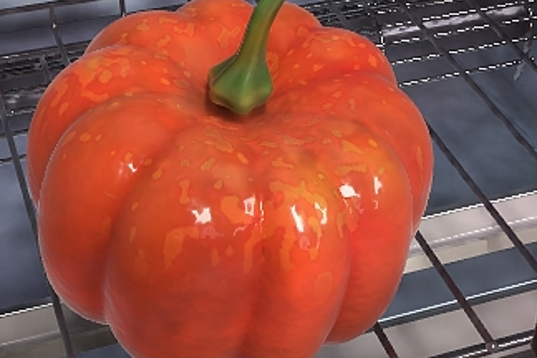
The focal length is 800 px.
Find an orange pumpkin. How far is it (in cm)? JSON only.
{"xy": [203, 242], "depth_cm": 13.5}
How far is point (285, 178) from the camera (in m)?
0.137
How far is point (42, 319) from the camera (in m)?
0.232
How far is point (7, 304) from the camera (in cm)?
26.0
